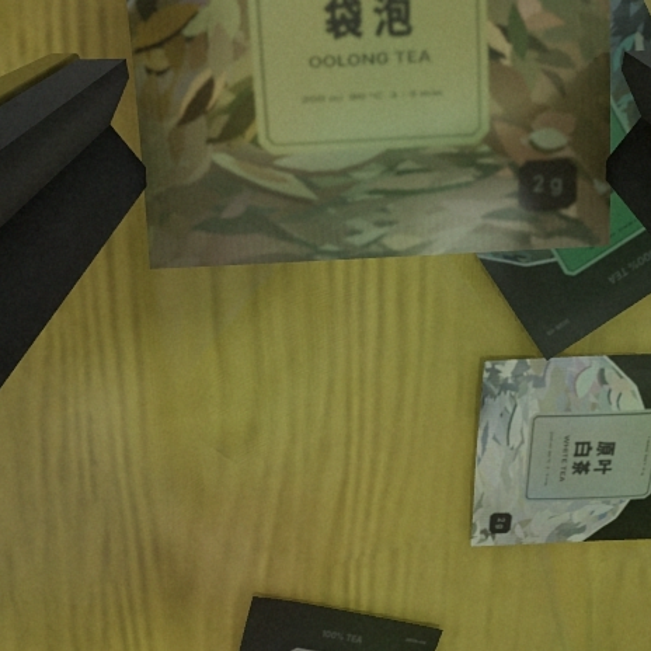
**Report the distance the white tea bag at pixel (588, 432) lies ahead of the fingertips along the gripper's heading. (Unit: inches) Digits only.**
2.7

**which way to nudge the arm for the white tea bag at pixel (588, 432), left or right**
right

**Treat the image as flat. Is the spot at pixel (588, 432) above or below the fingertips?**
below

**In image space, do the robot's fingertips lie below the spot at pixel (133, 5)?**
yes

